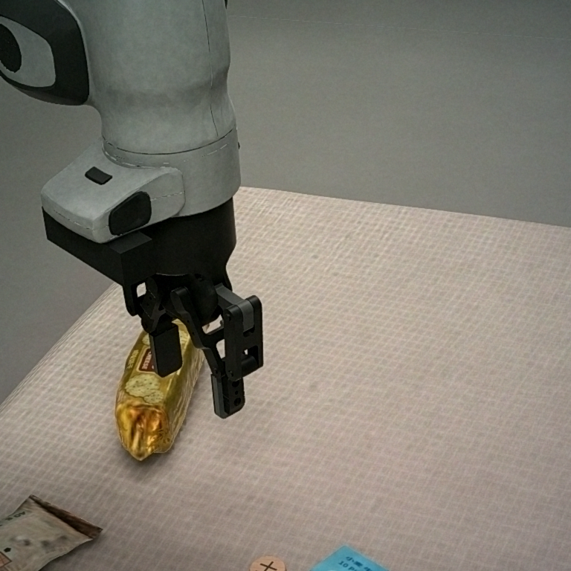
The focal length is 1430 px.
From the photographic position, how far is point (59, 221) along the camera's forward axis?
90.9 cm

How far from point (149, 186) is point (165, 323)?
0.576 ft

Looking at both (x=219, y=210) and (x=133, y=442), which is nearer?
(x=219, y=210)

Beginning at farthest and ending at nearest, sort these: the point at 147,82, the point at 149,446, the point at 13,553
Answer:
1. the point at 149,446
2. the point at 13,553
3. the point at 147,82

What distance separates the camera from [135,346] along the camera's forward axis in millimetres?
1205

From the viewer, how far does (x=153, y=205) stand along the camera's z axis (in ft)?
2.96

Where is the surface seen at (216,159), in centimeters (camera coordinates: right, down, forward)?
(-4.4, -8.0, 91.0)

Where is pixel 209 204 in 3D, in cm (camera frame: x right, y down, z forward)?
(-4.9, -5.3, 92.0)

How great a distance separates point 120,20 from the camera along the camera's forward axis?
85.3 centimetres

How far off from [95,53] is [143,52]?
0.128 ft

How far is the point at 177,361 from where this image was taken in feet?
3.49

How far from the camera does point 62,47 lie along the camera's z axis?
2.906 ft

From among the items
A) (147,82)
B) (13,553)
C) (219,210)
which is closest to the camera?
(147,82)

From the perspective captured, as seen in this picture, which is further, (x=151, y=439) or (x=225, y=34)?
(x=151, y=439)

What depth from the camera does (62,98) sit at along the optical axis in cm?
91.3

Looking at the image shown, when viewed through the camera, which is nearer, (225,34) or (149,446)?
(225,34)

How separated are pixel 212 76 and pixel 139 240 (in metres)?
0.11

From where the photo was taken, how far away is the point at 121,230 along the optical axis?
89.4cm

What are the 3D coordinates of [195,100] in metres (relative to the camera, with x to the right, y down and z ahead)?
(-0.056, -0.115, 0.885)

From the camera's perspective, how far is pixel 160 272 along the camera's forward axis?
0.95m

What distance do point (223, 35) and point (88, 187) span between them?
128 mm

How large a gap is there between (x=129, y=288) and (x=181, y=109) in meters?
0.20

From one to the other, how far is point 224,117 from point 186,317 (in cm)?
15.0
